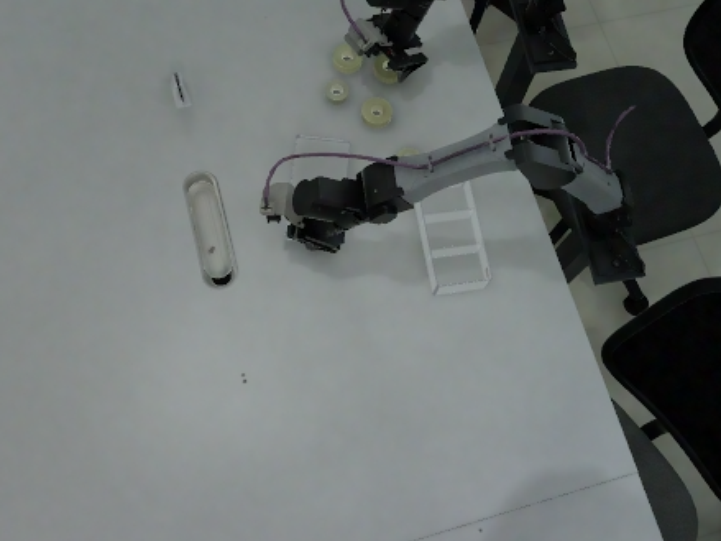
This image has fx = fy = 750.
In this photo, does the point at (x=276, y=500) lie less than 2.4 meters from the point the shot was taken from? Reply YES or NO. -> YES
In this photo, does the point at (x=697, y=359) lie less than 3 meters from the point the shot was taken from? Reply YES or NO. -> YES
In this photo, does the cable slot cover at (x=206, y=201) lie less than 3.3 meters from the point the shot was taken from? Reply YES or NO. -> YES
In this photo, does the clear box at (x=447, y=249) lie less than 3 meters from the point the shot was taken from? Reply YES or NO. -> YES
